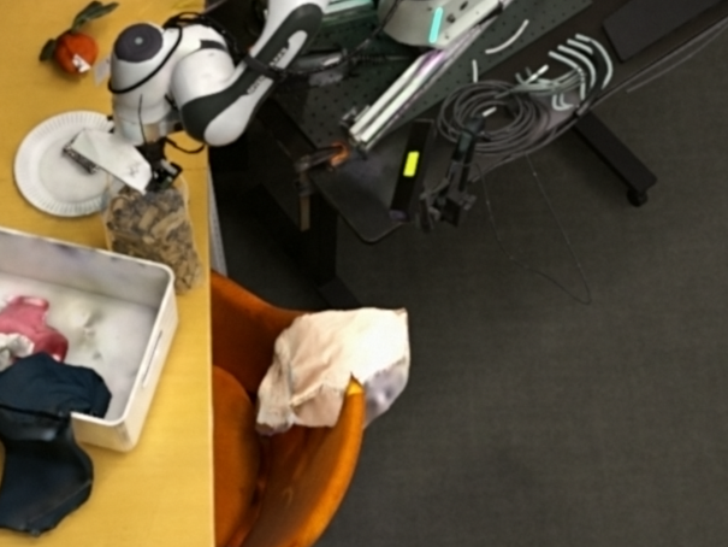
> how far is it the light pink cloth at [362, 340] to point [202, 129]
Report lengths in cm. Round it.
49 cm
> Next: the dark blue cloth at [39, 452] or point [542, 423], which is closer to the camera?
The dark blue cloth at [39, 452]
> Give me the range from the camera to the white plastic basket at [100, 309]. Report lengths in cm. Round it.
206 cm
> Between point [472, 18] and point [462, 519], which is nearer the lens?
Point [472, 18]
